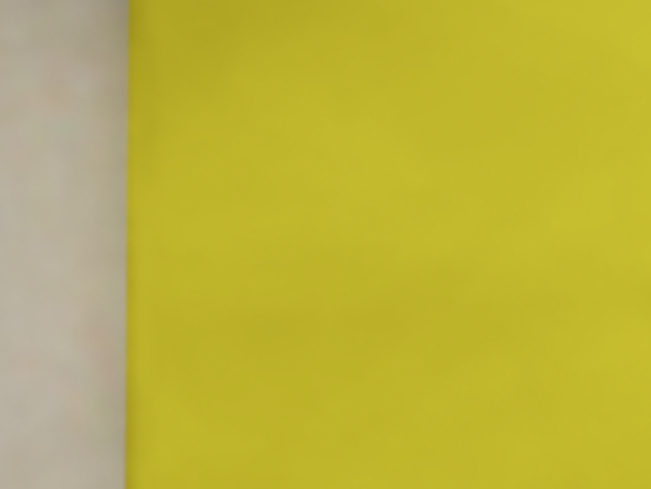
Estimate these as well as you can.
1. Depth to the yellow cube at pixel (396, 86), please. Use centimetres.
Depth: 14 centimetres.
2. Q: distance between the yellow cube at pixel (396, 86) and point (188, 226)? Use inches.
About 1 inch.
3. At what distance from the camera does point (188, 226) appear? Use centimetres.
Its depth is about 14 centimetres.
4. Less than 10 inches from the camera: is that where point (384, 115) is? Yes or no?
Yes.
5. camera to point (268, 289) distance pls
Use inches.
That's 5 inches.
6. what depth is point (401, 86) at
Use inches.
6 inches from the camera.
